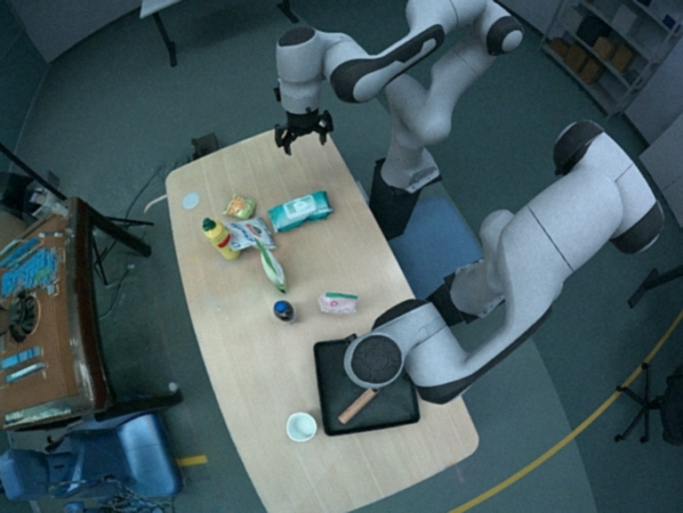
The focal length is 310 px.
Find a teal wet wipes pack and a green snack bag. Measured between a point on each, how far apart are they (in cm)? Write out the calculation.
Teal wet wipes pack: pixel (298, 209), depth: about 99.9 cm
Green snack bag: pixel (244, 212), depth: about 101.0 cm
Gap across the image: about 19.0 cm
Depth gap = 101.0 - 99.9 = 1.1 cm
Straight-line distance = sqrt(gap across the image^2 + depth gap^2) = sqrt(19.0^2 + 1.1^2) = 19.0 cm
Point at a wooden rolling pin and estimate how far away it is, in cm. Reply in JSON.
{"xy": [354, 409], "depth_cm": 80.6}
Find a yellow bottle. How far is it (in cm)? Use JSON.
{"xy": [220, 233], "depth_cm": 82.4}
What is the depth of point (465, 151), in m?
2.047
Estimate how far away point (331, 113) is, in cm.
216.6
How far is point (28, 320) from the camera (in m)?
0.849
